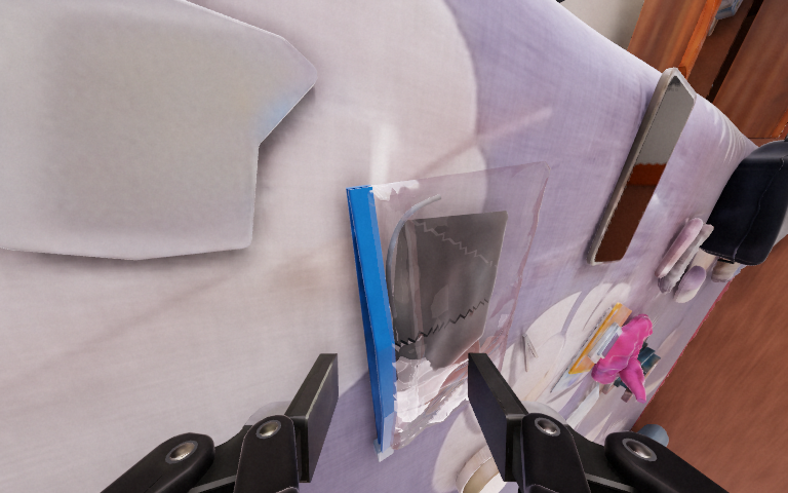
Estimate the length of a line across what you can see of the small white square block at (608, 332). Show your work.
Real span ≈ 12.2 cm
Edges: (581, 372), (626, 307)
Span in pixels = √((626 − 581)² + (372 − 307)²) = 79 px
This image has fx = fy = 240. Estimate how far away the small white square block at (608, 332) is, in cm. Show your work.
Distance = focal length × real span ÷ span in pixels = 240 × 12.2 ÷ 79 = 37.1 cm
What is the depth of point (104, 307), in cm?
7.5
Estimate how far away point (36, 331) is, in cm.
6.9
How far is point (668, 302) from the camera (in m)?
0.538
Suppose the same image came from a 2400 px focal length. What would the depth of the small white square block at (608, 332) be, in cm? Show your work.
Distance = focal length × real span ÷ span in pixels = 2400 × 12.2 ÷ 79 = 370.6 cm
